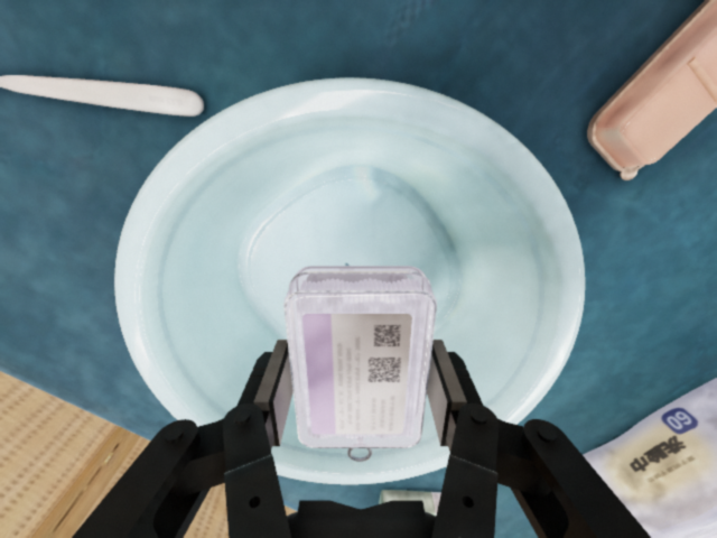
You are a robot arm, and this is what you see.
| sensor-to-pink toothbrush case at (678,76) distance | 18.1 centimetres |
| remaining fingertip advance to the toothbrush at (143,101) | 10.7 centimetres |
| the pink toothbrush case at (678,76) horizontal side vs hand | Right |
| the toothbrush at (143,101) left-right relation to gripper | Left |
| wrist image vertical delta from the gripper axis to the toothbrush at (143,101) | Up 10.9 centimetres |
